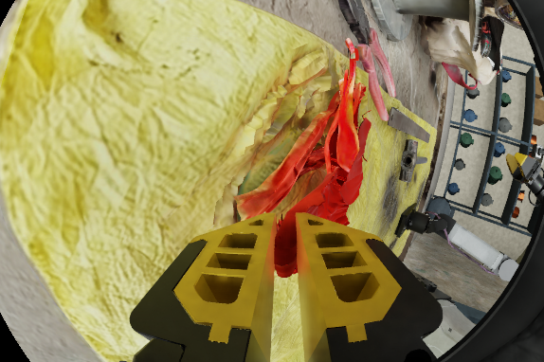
- the steel hammer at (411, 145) distance from fingertips: 400mm
- remaining gripper advance to the long saw blade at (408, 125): 295mm
- left or right from the fingertips to the long saw blade: Right
